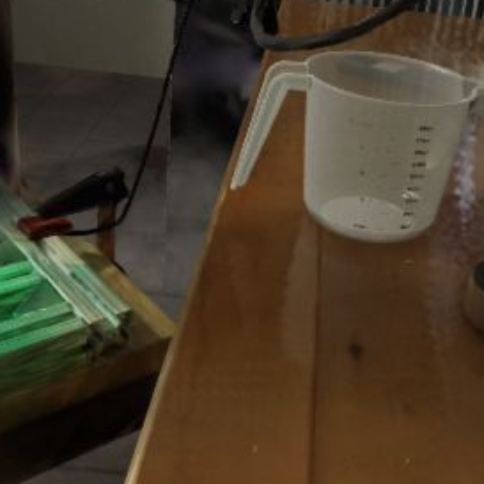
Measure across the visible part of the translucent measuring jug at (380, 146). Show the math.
True size ≈ 15.0 cm
Opposite edges: (257, 104), (450, 171)
Apparent size = √((450 - 257)² + (171 - 104)²) = 204 px
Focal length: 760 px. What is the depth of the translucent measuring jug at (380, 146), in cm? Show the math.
Depth = focal length × true size / apparent size = 760 × 15.0 / 204 = 55.9 cm
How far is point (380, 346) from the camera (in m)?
0.465
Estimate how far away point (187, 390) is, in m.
0.410
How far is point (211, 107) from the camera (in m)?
1.856
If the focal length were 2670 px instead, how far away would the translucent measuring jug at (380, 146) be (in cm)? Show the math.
Depth = focal length × true size / apparent size = 2670 × 15.0 / 204 = 196.3 cm
